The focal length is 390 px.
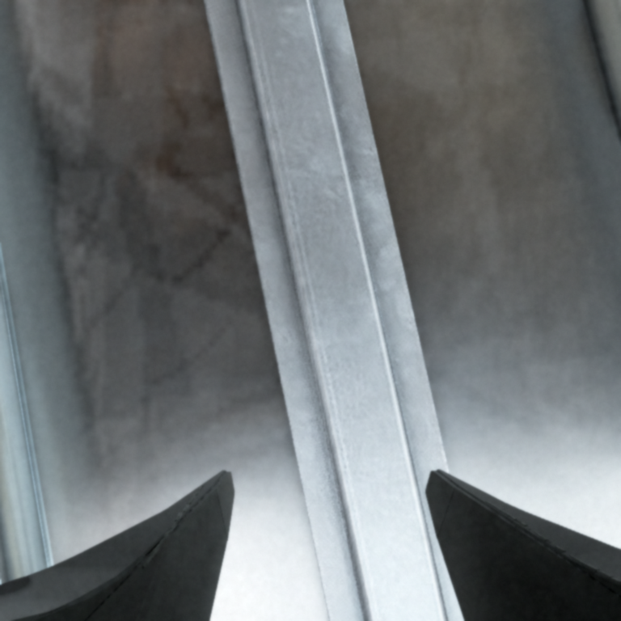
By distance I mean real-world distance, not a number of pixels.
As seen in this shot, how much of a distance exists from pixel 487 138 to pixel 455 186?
3.6cm

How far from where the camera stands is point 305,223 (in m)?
0.221

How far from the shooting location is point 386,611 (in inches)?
8.20

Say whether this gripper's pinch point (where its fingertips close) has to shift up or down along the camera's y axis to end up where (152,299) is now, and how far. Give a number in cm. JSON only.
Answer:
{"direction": "up", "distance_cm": 5.4}

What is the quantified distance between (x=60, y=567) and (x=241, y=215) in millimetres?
197

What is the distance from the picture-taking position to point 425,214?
233 mm

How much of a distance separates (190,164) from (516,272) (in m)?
0.205

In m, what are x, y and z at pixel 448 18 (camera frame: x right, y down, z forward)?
(0.086, -0.182, 0.241)

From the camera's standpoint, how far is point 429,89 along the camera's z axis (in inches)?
9.36

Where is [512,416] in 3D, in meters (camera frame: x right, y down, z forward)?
(0.118, 0.062, 0.226)

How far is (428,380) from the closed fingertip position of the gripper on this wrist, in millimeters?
124

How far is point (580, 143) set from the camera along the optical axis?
0.780ft

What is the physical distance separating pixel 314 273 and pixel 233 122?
0.343 feet

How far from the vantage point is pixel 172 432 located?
0.222 metres

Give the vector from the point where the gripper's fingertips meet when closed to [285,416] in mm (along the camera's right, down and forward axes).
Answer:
(-21, 14, 106)

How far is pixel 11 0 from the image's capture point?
9.28 inches

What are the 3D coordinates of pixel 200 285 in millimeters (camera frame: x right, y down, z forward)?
(-64, -14, 227)

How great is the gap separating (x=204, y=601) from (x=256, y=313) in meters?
0.151

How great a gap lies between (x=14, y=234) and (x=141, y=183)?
0.259 ft

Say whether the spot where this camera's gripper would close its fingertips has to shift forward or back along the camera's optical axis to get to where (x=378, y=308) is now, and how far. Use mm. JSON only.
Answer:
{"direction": "forward", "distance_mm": 106}

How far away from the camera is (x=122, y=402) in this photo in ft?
0.729

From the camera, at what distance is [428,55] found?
23.9 centimetres
